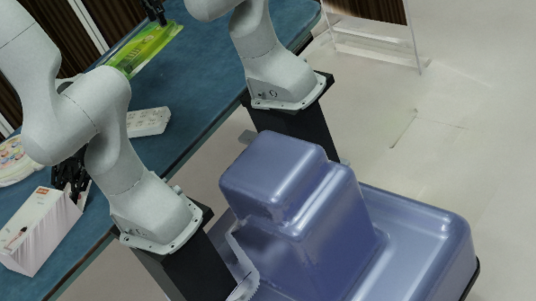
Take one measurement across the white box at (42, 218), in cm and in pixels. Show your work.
Physical size ~ 13.7 cm
Endpoints: (24, 202), (64, 237)
Size in the image = sqrt((64 - 24)**2 + (237 - 202)**2) = 53 px
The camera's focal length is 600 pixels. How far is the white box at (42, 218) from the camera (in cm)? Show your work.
Depth = focal length * physical size / size in the image = 600 * 13.7 / 53 = 155.1 cm
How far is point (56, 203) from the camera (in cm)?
149.7
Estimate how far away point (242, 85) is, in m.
1.746
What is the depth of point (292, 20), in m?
1.915
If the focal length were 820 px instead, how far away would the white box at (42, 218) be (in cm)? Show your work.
Depth = focal length * physical size / size in the image = 820 * 13.7 / 53 = 212.0 cm
